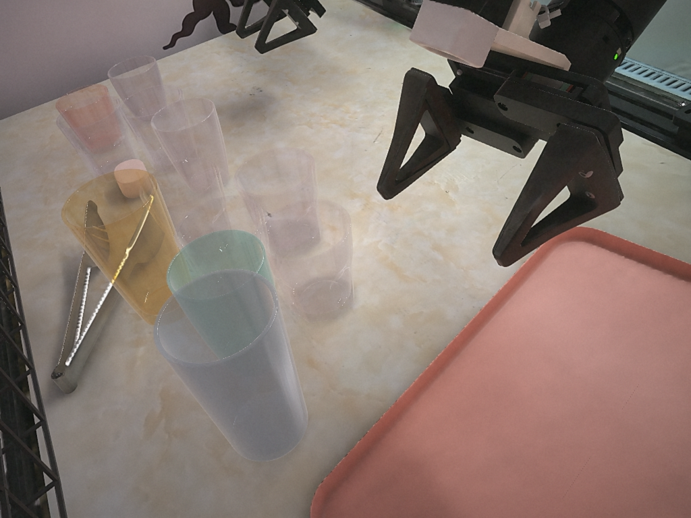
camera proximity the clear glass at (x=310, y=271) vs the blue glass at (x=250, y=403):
The blue glass.
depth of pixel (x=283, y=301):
57.1 cm.
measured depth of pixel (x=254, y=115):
85.6 cm.
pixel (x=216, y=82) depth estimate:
95.9 cm.
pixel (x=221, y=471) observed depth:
45.0 cm.
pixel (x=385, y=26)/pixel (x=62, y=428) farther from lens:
Pixel (x=385, y=26).
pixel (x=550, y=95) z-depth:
30.8 cm.
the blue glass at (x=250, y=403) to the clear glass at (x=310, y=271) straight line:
13.6 cm.
